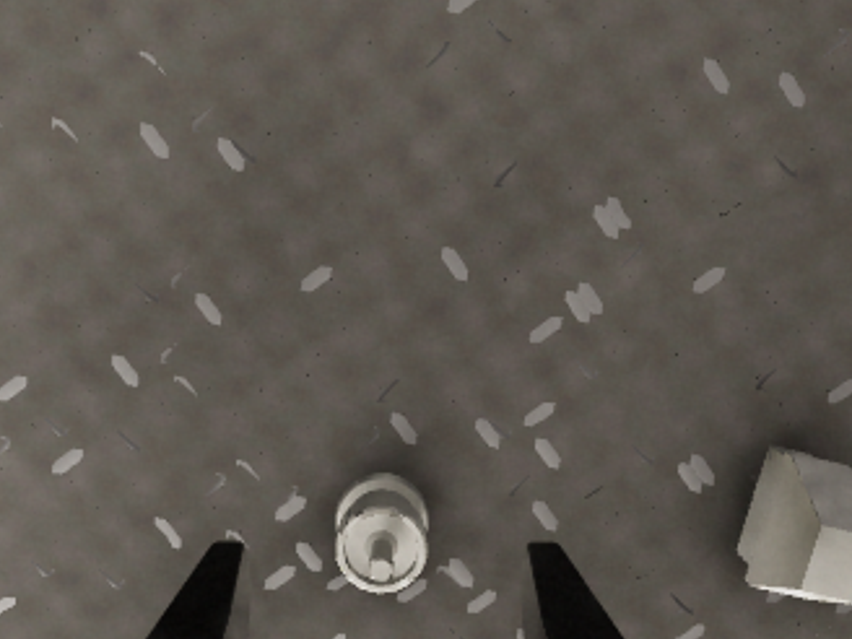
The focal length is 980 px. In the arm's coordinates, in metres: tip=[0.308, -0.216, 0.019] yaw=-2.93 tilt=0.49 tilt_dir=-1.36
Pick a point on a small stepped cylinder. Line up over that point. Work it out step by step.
Small stepped cylinder: at (388, 554)
Going straight down, the gripper lands at: (386, 520)
Error right in the image ≈ 0.001 m
Error up in the image ≈ -0.002 m
Image right, in the arm's axes = (cos(yaw), sin(yaw)) = (cos(-2.93), sin(-2.93)) = (-0.978, -0.210)
Image up, in the arm's axes = (-sin(yaw), cos(yaw)) = (0.210, -0.978)
Move = error right × image right + error up × image up = 0.001 × (-0.978, -0.210) + (-0.002) × (0.210, -0.978) = (-0.001, 0.002) m
Target = tip + move = (0.308, -0.216) + (-0.001, 0.002) = (0.307, -0.214) m
Distance to move = √((-0.001)² + 0.002²) = 0.002 m
Lined up before moving (within 0.02 m)? 0.002 < 0.02, so yes
